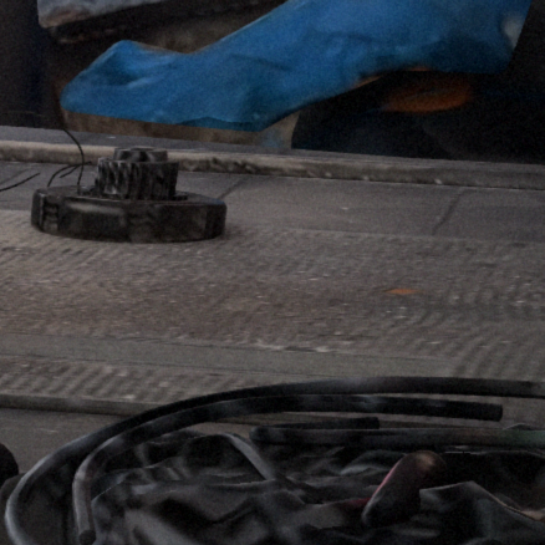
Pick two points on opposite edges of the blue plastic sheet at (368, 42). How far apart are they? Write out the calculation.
Actual size: about 33.2 cm
Endpoints: (77, 113), (529, 4)
Apparent size = sqrt((529 - 77)^2 + (113 - 4)^2) = 465 px
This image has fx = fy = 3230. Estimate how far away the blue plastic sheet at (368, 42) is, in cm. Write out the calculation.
Depth = focal length * actual size / apparent size = 3230 * 33.2 / 465 = 230.6 cm
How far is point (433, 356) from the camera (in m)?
1.434
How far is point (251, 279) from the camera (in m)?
1.641
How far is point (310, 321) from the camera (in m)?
1.517
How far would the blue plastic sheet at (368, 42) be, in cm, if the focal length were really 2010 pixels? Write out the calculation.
Depth = focal length * actual size / apparent size = 2010 * 33.2 / 465 = 143.5 cm
